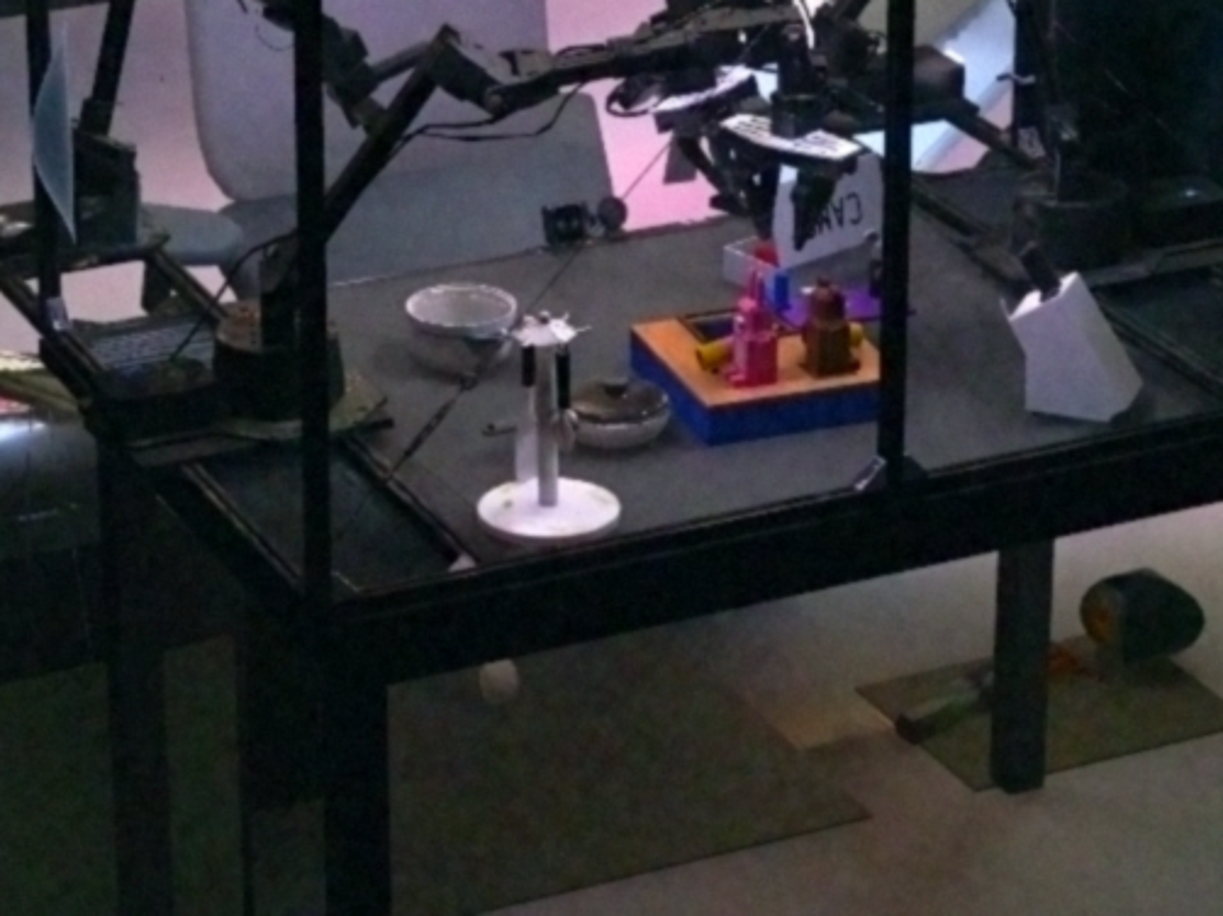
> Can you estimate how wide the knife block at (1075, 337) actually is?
approx. 0.11 m
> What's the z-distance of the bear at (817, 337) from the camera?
approx. 4.51 m
